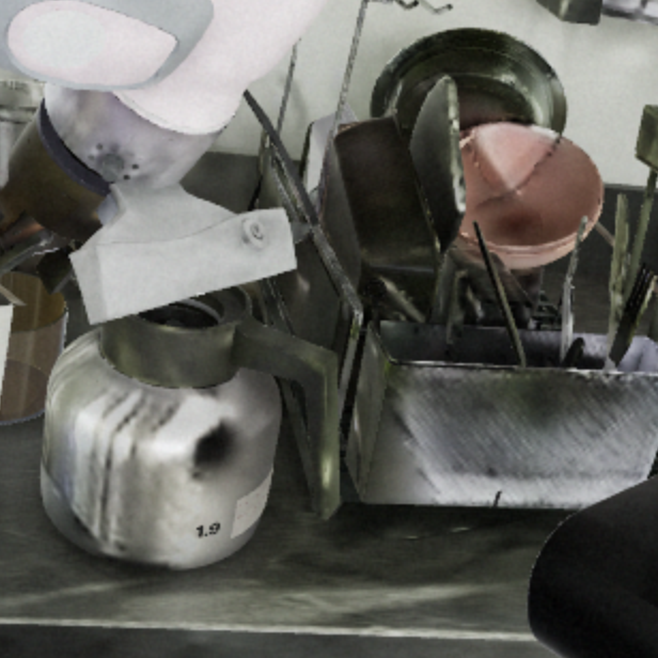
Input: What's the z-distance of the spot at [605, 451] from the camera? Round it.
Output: 83 cm.
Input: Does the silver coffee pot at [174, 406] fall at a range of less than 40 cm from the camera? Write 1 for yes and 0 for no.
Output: 0
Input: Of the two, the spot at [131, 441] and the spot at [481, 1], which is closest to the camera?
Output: The spot at [131, 441].
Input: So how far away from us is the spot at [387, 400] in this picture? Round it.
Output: 77 cm.
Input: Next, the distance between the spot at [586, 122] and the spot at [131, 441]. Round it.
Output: 75 cm.
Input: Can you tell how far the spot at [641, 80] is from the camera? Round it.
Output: 129 cm.
